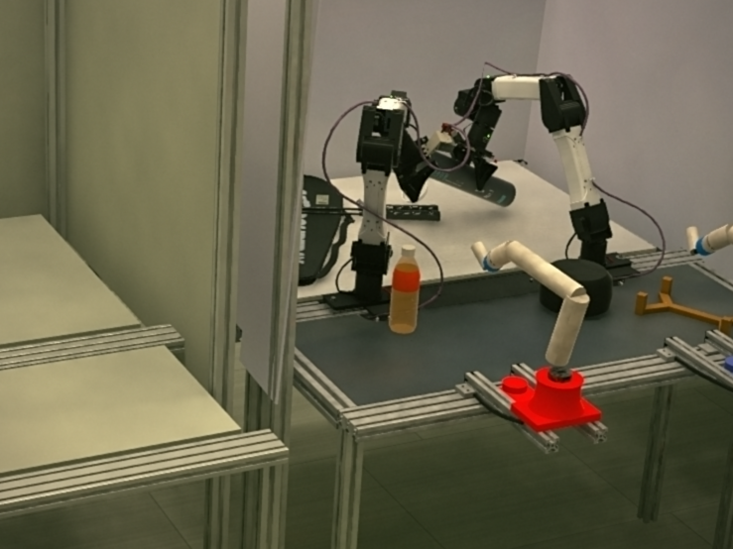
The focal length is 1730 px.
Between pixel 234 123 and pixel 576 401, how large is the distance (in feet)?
2.792

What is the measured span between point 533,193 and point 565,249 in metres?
0.540

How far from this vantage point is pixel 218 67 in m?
3.229

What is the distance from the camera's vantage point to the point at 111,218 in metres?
4.016

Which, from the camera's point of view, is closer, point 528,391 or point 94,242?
point 528,391

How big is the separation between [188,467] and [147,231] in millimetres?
793

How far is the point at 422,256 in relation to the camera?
4.213 meters

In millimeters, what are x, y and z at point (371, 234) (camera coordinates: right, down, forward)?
(11, -89, 3845)

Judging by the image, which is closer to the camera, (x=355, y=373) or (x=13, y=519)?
(x=355, y=373)

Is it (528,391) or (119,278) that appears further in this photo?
(119,278)

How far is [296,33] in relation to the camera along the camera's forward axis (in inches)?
129.50

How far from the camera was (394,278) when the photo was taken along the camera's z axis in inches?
147.59

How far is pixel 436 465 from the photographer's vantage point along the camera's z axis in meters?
4.817

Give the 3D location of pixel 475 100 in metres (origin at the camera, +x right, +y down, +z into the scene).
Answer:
(0.270, -0.430, 4.266)

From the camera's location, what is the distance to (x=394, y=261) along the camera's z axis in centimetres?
417.2

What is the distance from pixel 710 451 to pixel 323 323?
5.453ft

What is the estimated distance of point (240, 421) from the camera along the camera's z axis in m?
4.983
